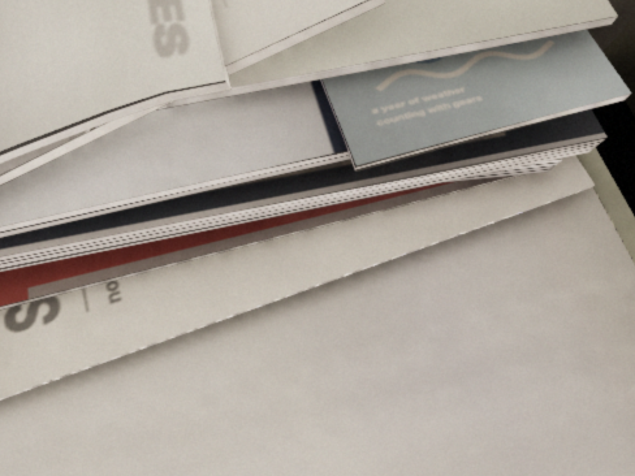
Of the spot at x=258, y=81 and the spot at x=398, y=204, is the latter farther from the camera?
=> Yes.
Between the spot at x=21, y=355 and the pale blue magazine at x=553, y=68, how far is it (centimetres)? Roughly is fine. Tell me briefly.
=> Roughly 25 centimeters.
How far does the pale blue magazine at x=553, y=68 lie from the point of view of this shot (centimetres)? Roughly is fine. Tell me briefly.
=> The pale blue magazine at x=553, y=68 sits about 17 centimeters away.
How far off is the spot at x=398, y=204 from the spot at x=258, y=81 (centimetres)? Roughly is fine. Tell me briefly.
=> approx 9 centimeters
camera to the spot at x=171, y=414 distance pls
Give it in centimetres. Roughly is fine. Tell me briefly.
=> Estimated at 18 centimeters.
